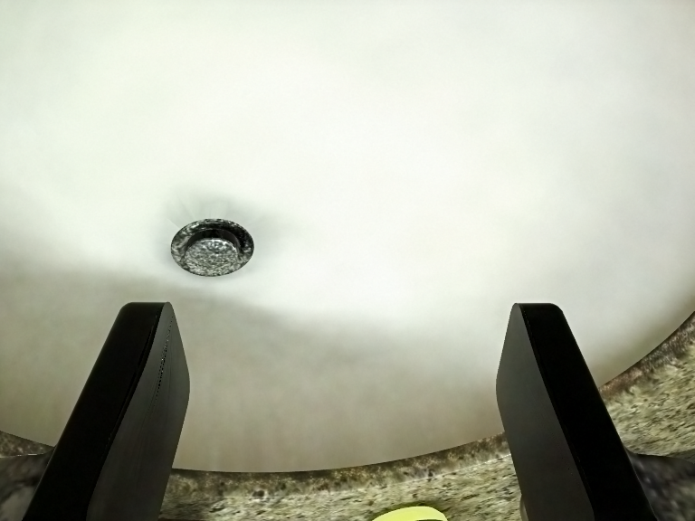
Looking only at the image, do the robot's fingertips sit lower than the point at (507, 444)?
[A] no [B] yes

A

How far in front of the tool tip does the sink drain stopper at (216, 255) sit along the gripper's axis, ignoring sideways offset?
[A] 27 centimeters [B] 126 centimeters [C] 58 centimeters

A

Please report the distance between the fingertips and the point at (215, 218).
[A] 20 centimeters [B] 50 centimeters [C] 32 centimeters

C

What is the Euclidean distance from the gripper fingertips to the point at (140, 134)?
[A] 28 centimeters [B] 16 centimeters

A

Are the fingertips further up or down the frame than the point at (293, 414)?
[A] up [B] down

A

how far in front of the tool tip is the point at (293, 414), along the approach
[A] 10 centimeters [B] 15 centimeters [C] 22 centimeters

C

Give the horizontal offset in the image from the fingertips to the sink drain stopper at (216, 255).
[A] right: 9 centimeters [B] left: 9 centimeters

B

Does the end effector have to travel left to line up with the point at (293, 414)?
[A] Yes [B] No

A

